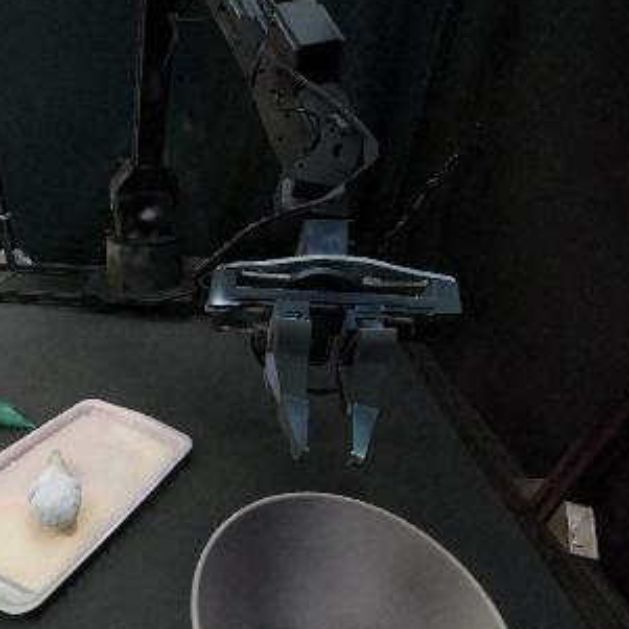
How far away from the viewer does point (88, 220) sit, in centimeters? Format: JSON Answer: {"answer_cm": 84.4}
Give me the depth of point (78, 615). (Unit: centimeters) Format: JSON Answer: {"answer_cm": 18.7}
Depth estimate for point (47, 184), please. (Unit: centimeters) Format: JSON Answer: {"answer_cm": 78.7}
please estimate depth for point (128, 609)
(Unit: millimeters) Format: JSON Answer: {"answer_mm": 201}
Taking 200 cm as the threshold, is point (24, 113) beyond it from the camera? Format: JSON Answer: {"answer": false}
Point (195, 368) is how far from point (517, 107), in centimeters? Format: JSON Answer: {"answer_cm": 45.7}
